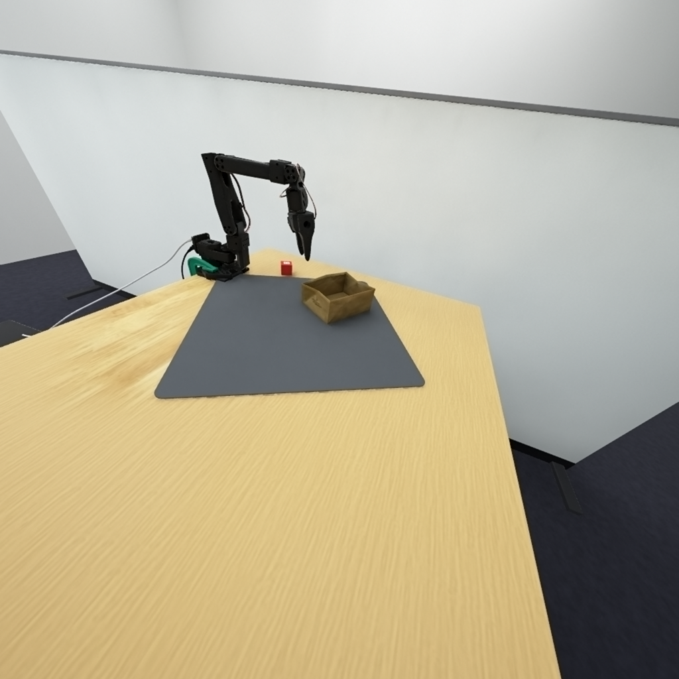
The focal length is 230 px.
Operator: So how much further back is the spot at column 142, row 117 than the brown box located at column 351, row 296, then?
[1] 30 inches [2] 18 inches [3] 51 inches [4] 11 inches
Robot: [2]
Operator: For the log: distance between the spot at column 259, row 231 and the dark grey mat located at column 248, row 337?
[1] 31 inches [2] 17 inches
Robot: [1]
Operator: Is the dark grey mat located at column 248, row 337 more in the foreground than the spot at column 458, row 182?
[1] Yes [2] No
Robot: [1]
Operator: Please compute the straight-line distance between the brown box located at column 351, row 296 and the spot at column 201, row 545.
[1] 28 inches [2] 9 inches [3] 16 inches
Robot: [3]
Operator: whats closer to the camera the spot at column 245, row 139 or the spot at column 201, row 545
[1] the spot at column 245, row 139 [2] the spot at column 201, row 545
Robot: [2]
